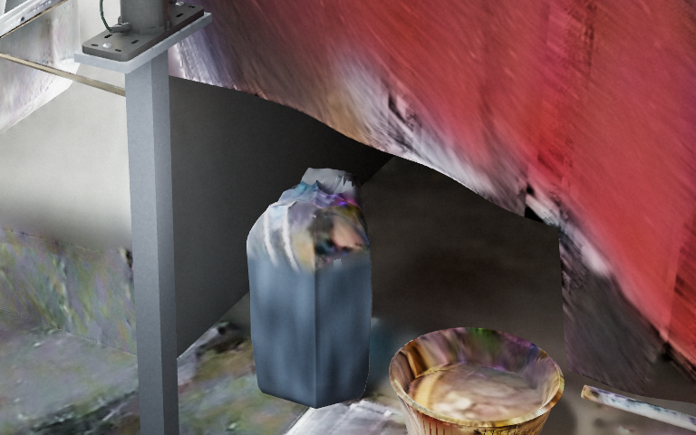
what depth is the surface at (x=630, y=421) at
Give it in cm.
254 cm

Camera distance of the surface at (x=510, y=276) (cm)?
296 cm

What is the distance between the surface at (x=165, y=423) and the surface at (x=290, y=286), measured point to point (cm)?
32 cm

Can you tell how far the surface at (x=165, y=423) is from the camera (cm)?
225 cm

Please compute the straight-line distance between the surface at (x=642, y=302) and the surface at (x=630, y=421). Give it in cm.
42 cm

